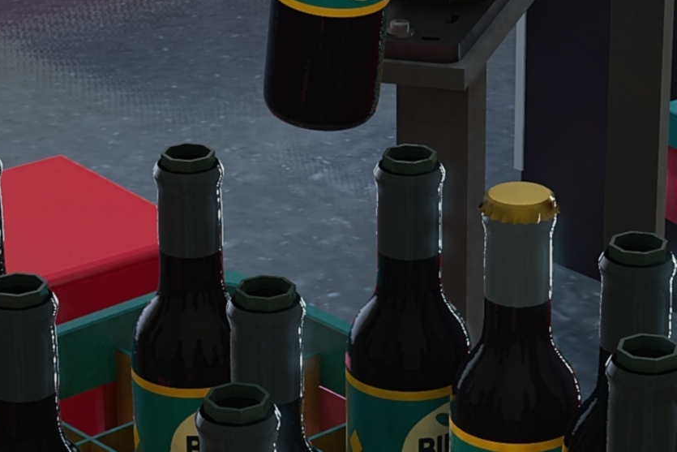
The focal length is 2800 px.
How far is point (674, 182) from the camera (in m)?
2.46
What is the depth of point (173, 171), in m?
1.14
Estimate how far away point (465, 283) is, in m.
1.61
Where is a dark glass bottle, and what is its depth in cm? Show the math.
Pixel: (306, 81)
Edges: (266, 50), (383, 60)
Size in pixels = √((383 - 266)² + (60 - 50)²) = 117 px
Actual size ≈ 5.2 cm
Distance = focal length × actual size / size in pixels = 2800 × 5.2 / 117 = 124.4 cm
